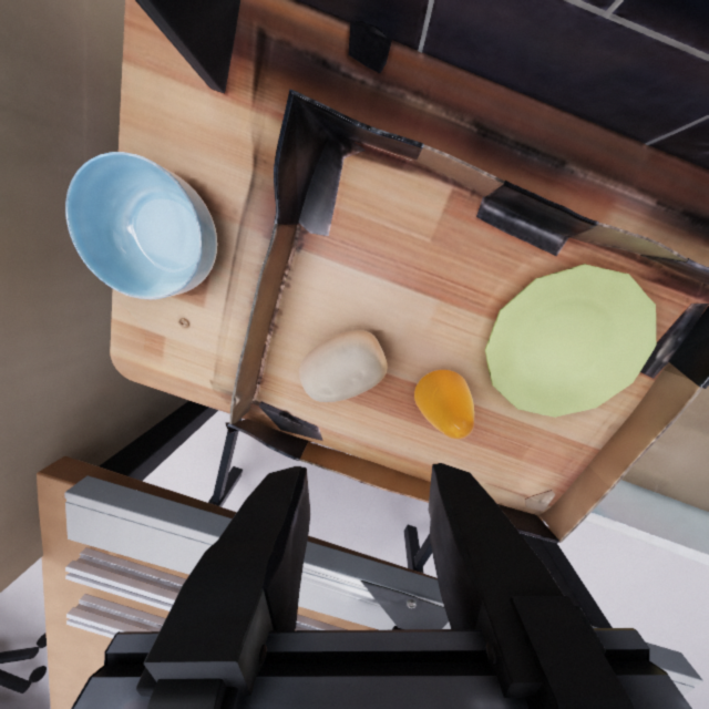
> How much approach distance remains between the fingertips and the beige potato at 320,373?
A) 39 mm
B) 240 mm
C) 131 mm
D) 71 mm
D)
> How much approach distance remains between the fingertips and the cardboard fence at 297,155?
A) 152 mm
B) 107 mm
B)
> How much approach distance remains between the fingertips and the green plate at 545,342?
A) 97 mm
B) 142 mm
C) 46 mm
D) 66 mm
A)
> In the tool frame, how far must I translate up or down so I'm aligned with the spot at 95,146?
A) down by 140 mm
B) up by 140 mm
B)
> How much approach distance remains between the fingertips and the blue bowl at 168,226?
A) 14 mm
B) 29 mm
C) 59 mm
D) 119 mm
D)
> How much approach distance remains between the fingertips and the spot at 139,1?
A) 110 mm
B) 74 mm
B)
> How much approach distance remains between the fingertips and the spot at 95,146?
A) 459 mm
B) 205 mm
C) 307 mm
B)
